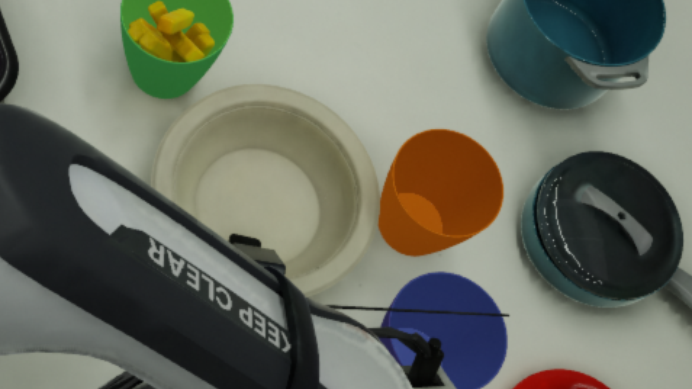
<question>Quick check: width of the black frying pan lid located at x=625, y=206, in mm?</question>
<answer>Roughly 112 mm</answer>
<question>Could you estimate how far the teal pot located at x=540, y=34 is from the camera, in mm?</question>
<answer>Roughly 803 mm</answer>
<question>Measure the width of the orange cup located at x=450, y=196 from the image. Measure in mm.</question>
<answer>Roughly 81 mm</answer>
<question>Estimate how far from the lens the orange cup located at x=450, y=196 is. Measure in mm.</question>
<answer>Roughly 798 mm</answer>
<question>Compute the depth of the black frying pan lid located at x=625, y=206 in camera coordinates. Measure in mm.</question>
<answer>Roughly 799 mm</answer>
